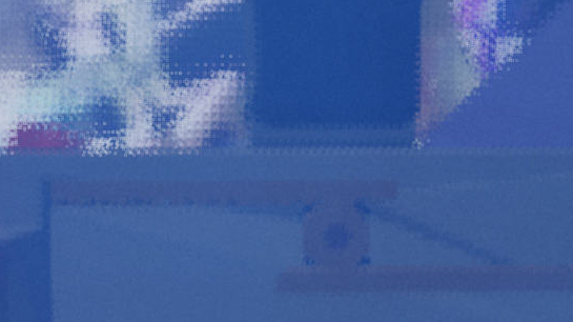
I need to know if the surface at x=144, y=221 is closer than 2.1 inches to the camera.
No.
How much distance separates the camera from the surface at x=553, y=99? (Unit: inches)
3.3 inches.
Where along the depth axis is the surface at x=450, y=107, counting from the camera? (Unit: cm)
8.4 centimeters.
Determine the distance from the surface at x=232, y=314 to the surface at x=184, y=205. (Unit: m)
0.010 meters.
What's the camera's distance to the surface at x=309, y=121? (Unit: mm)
85 millimeters.
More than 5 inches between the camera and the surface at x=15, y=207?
No.
